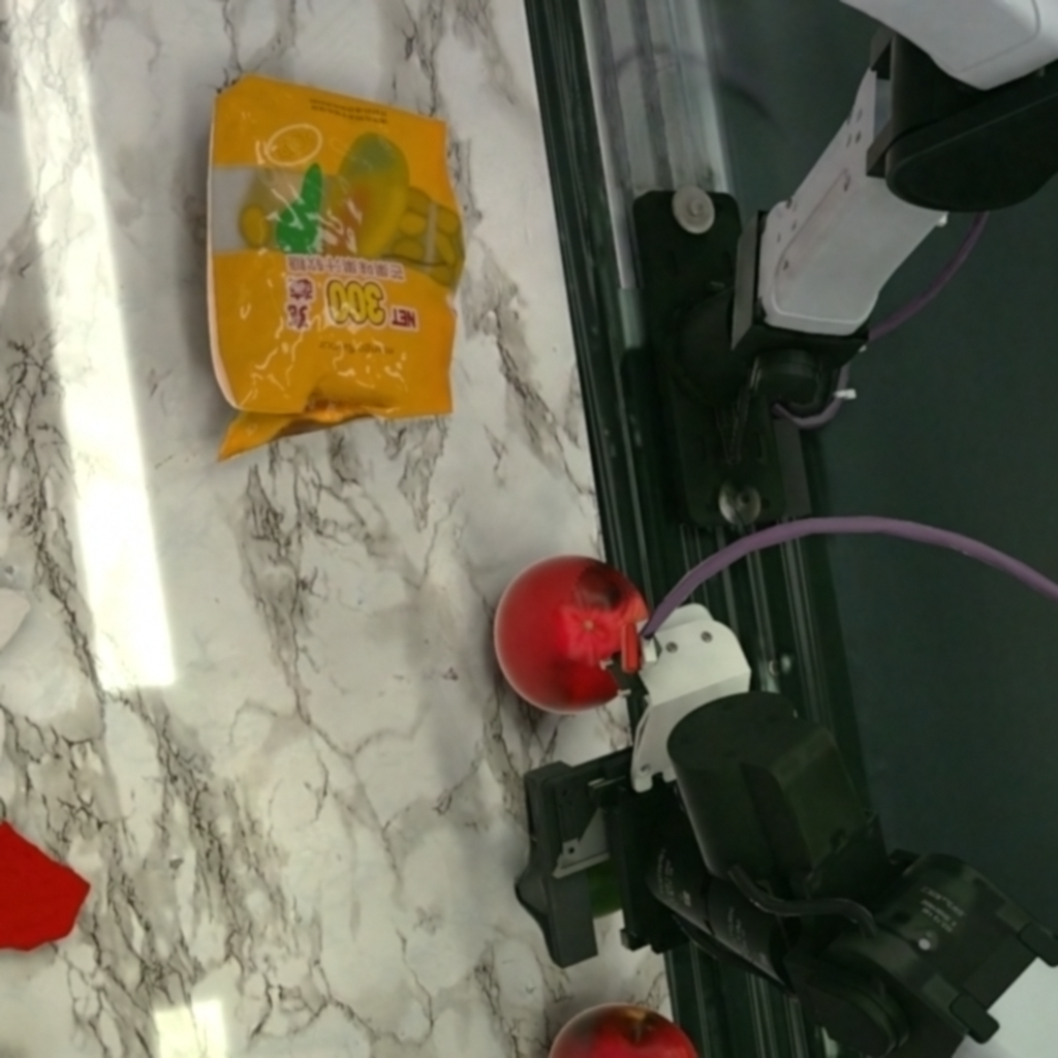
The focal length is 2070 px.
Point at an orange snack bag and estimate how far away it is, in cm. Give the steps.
Pixel: (301, 299)
Edge pixels: (336, 92), (336, 426)
Span in the image = 426 - 92 = 334 px
Actual span ≈ 18.0 cm
Distance = focal length * actual span / span in the image = 2070 * 18.0 / 334 = 111.6 cm
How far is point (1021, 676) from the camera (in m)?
1.319
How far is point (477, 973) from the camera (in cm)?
109.1
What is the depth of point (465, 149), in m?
1.183
